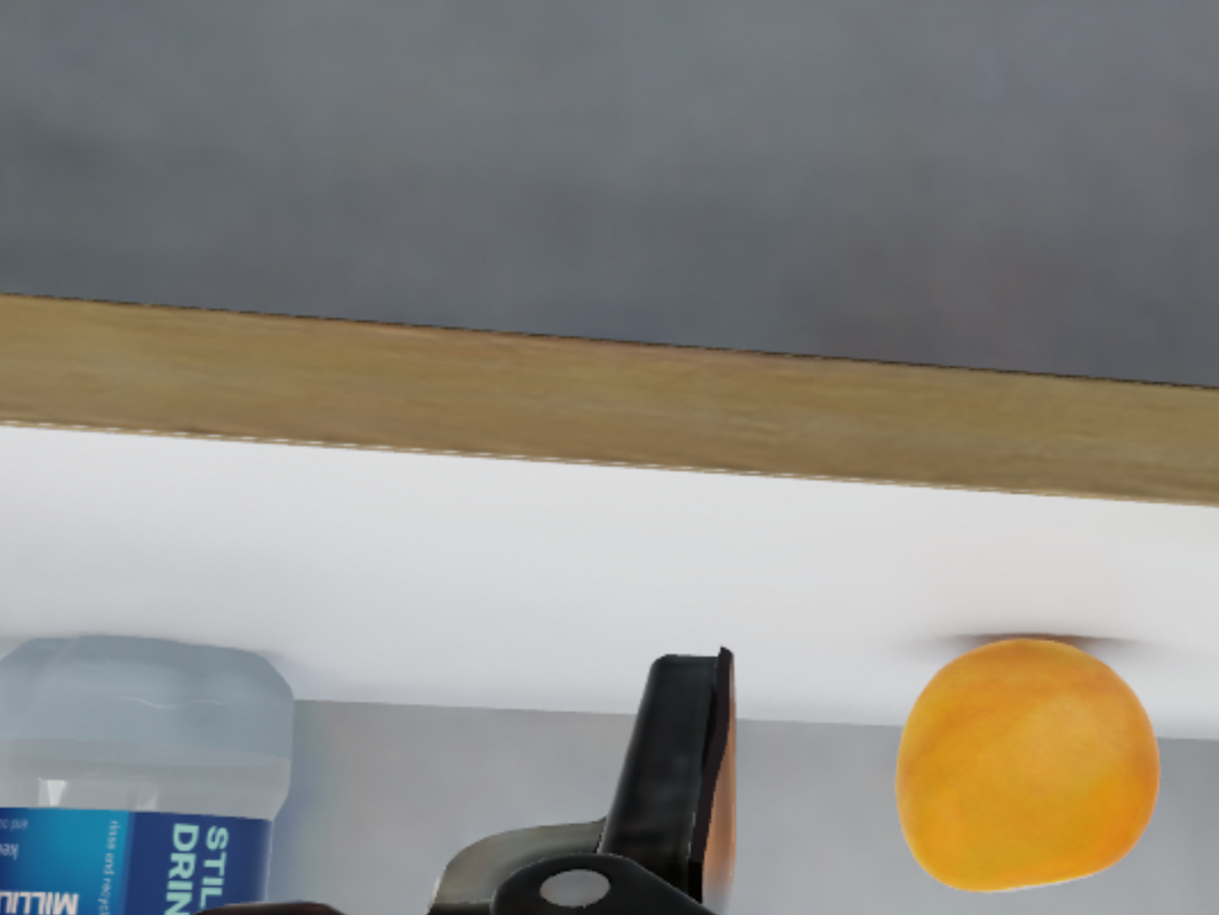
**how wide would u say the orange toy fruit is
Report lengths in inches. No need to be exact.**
about 2 inches

